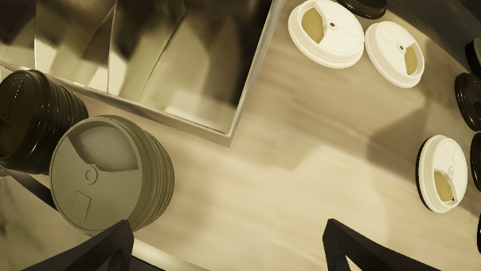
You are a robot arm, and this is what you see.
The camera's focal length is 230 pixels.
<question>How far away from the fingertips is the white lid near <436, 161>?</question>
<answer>~24.1 cm</answer>
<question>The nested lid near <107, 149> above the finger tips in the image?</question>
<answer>Yes</answer>
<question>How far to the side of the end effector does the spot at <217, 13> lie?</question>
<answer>Left by 1.1 cm</answer>
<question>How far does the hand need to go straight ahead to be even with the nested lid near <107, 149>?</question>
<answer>~5.9 cm</answer>
